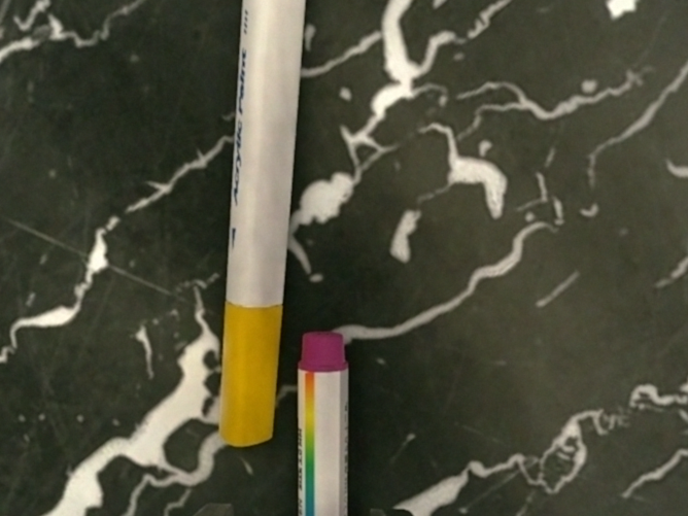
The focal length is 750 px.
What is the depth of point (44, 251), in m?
0.168
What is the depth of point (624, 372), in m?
0.170
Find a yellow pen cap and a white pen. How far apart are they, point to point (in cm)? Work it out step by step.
Yellow pen cap: pixel (240, 391), depth ≈ 15.9 cm
White pen: pixel (329, 394), depth ≈ 16.0 cm
Gap across the image ≈ 1.9 cm
Depth gap = 16.0 − 15.9 = 0.1 cm
Straight-line distance = √(gap across the image² + depth gap²) = √(1.9² + 0.1²) = 1.9 cm
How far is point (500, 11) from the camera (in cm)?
16.3
